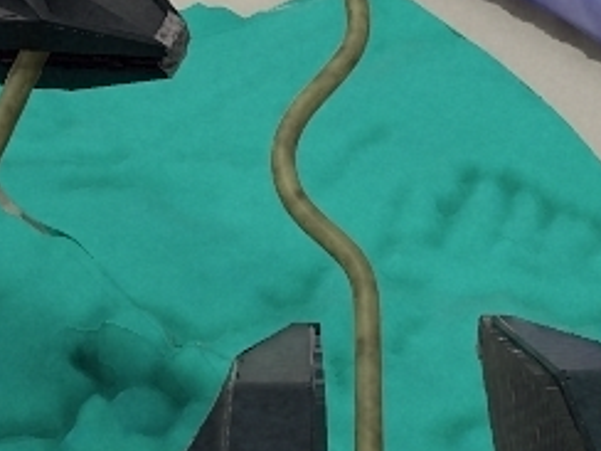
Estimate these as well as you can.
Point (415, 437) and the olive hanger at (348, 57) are 0.170 metres apart.
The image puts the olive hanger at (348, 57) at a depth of 0.145 metres.
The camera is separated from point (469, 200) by 0.375 metres.
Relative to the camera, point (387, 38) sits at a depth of 0.469 metres.
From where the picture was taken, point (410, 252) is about 0.350 metres away.
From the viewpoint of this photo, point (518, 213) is 0.370 metres away.
